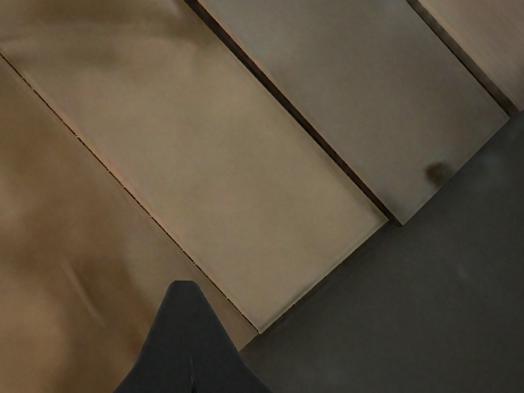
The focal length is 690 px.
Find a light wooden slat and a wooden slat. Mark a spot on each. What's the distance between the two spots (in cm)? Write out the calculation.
Light wooden slat: at (224, 212), depth ≈ 21.4 cm
Wooden slat: at (385, 70), depth ≈ 21.7 cm
Difference in the image plane ≈ 6.8 cm
Depth difference = 21.7 - 21.4 = 0.3 cm
Total distance = sqrt(difference in the image plane^2 + depth difference^2) = sqrt(6.8^2 + 0.3^2) = 6.8 cm
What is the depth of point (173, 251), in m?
0.21
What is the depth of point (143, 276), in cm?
21.3
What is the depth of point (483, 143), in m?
0.22
